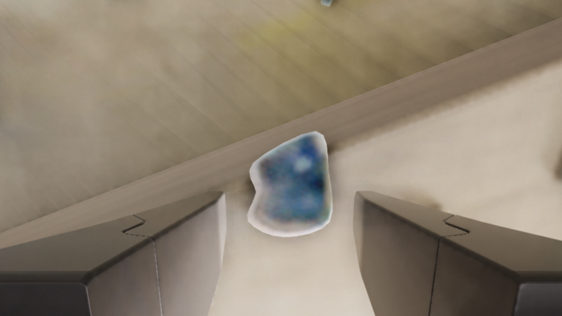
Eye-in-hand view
Can you tell me whether the spot at pixel (x=406, y=289) or the blue scrap @ (x=297, y=205) is closer to the camera? Use a full sentence.
Answer: When the spot at pixel (x=406, y=289) and the blue scrap @ (x=297, y=205) are compared by distance to the camera, the closer is the spot at pixel (x=406, y=289).
For this image, is the spot at pixel (x=200, y=147) less than 70 mm away from the camera? (Y/N)
Answer: N.
Please report the distance between the lens and the spot at pixel (x=446, y=44). Use millimetres. Use a full sentence.
Answer: The depth of the spot at pixel (x=446, y=44) is 152 mm.
In terms of depth, which comes first from the camera: the spot at pixel (x=302, y=154) or the spot at pixel (x=121, y=158)? Use a full sentence.
Answer: Depth-wise, of the spot at pixel (x=302, y=154) and the spot at pixel (x=121, y=158), the nearer is the spot at pixel (x=302, y=154).
How far is the spot at pixel (x=200, y=147) located from the blue scrap @ (x=297, y=205) in millimetres? Use a full sentence.
Answer: The spot at pixel (x=200, y=147) and the blue scrap @ (x=297, y=205) sit about 43 mm from each other.
Along the viewing direction, how far away is the spot at pixel (x=438, y=44) in millimetres? Use a full sentence.
Answer: Looking through the camera, the spot at pixel (x=438, y=44) is about 152 mm away.
How far does the camera sit from the spot at pixel (x=302, y=45) in millimetres? Use a full sentence.
Answer: The range from the camera to the spot at pixel (x=302, y=45) is 152 mm.
